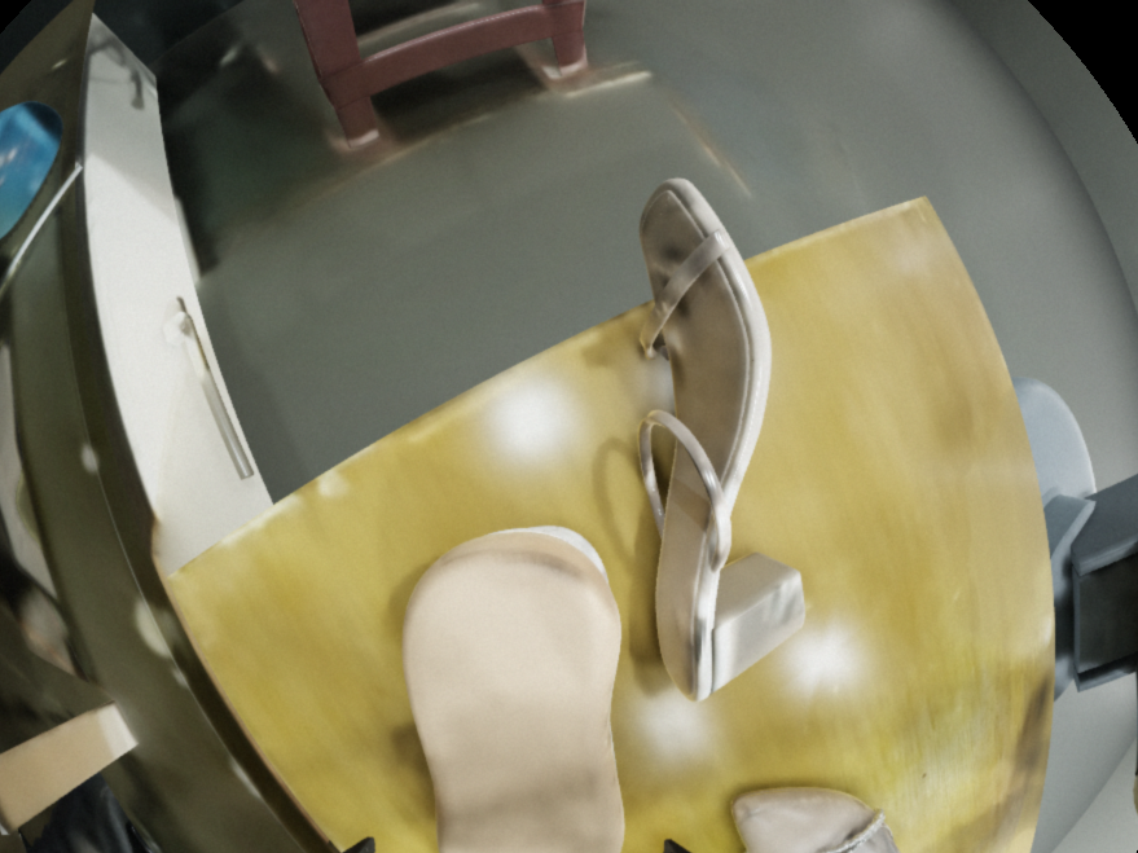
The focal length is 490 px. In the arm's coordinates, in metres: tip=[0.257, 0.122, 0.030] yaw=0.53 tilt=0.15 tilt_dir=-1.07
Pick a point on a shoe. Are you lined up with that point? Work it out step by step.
Shoe: at (483, 713)
Spot straight below the gripper: (522, 755)
Gap right in the picture: about -0.017 m
Gap up in the picture: about 0.026 m
Picture right, in the arm's axes = (cos(yaw), sin(yaw)) = (cos(0.53), sin(0.53)) = (0.863, 0.506)
Picture up, in the arm's axes = (-sin(yaw), cos(yaw)) = (-0.506, 0.863)
Move = gap right * picture right + gap up * picture up = -0.017 * (0.863, 0.506) + 0.026 * (-0.506, 0.863) = (-0.028, 0.014) m
New position = tip + move = (0.257, 0.122) + (-0.028, 0.014) = (0.229, 0.136) m
Distance to move = sqrt((-0.028)^2 + 0.014^2) = 0.031 m
Lined up (within 0.02 m)? 0.031 >= 0.02, so no
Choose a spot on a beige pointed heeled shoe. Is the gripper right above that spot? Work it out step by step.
Beige pointed heeled shoe: at (846, 849)
Spot straight below the gripper: (522, 755)
Gap right in the picture: about 0.232 m
Gap up in the picture: about -0.132 m
Picture right, in the arm's axes = (cos(yaw), sin(yaw)) = (cos(0.53), sin(0.53)) = (0.863, 0.506)
Picture up, in the arm's axes = (-sin(yaw), cos(yaw)) = (-0.506, 0.863)
Move = gap right * picture right + gap up * picture up = 0.232 * (0.863, 0.506) + (-0.132) * (-0.506, 0.863) = (0.267, 0.003) m
New position = tip + move = (0.257, 0.122) + (0.267, 0.003) = (0.524, 0.125) m
Distance to move = sqrt(0.267^2 + 0.003^2) = 0.267 m
Lined up (within 0.02 m)? 0.267 >= 0.02, so no
